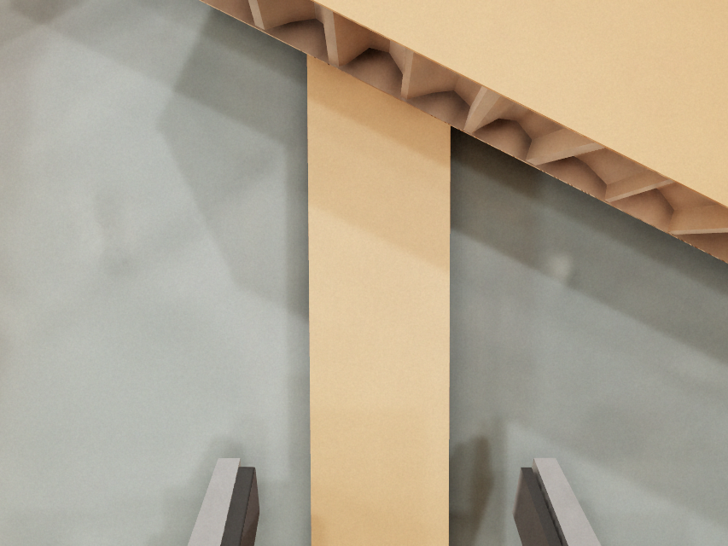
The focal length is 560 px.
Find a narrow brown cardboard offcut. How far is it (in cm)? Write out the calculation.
Location: (393, 244)
Endpoints: (309, 300), (449, 300)
Apparent size = 449 - 309 = 140 px
Actual size ≈ 2.6 cm
Depth = focal length * actual size / apparent size = 560 * 2.6 / 140 = 10.4 cm
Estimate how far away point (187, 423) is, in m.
0.131
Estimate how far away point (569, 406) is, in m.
0.130
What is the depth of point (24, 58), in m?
0.127
